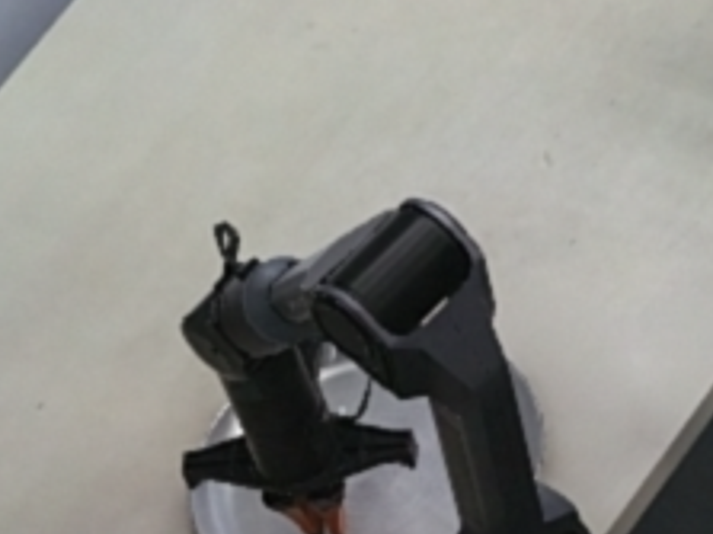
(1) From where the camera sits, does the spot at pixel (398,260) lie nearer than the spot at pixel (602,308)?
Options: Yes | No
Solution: Yes
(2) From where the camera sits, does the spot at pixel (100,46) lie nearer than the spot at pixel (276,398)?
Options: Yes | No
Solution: No
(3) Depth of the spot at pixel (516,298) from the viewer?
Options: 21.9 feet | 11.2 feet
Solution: 11.2 feet
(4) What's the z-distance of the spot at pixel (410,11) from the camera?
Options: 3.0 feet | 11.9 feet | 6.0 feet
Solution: 11.9 feet
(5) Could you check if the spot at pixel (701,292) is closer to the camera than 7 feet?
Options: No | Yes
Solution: No
